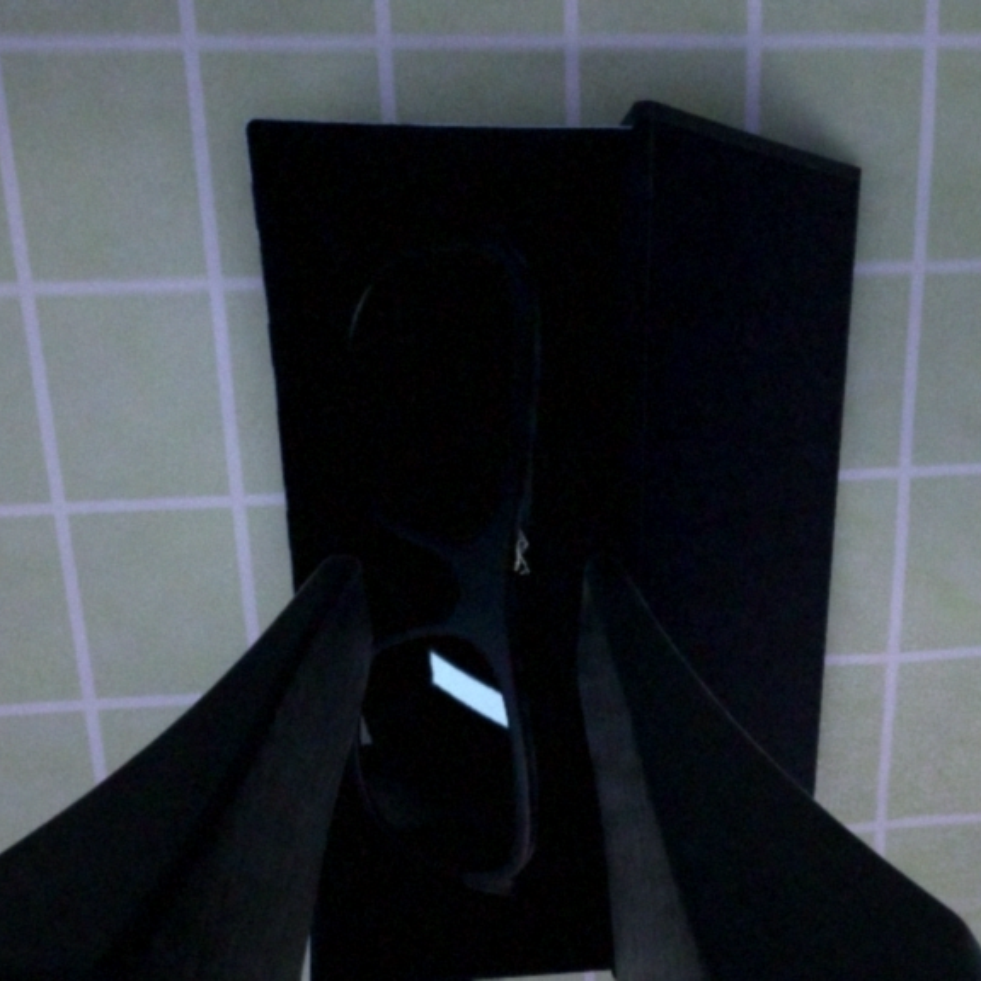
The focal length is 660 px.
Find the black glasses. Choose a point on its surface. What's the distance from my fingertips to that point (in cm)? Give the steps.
Where the fingertips would meet: pixel (472, 592), depth ≈ 11.6 cm
Black glasses: pixel (421, 448), depth ≈ 12.8 cm
Forward = object depth − fingertip depth = 12.8 − 11.6 = 1.2 cm
Right of the fingertips ≈ -1.1 cm
Down from the fingertips ≈ -2.6 cm
Total distance = √(forward² + right² + down²) = √(1.2² + (-1.1)² + (-2.6)²) = 3.1 cm
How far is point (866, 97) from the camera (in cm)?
14.5
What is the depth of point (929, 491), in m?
0.161
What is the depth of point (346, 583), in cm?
10.4
